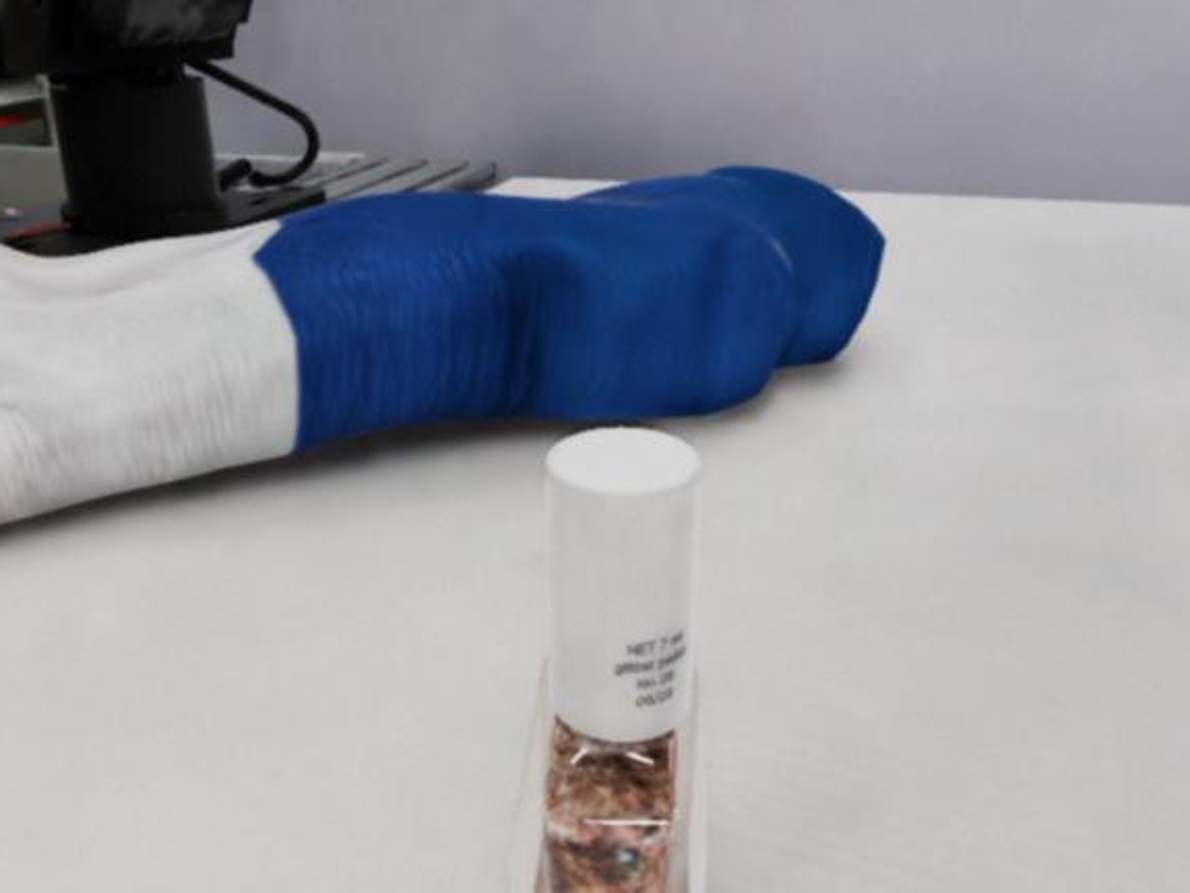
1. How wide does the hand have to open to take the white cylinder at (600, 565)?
1.5 centimeters.
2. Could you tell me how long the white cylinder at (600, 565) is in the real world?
3.3 centimeters.
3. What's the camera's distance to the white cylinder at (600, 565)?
11.1 centimeters.
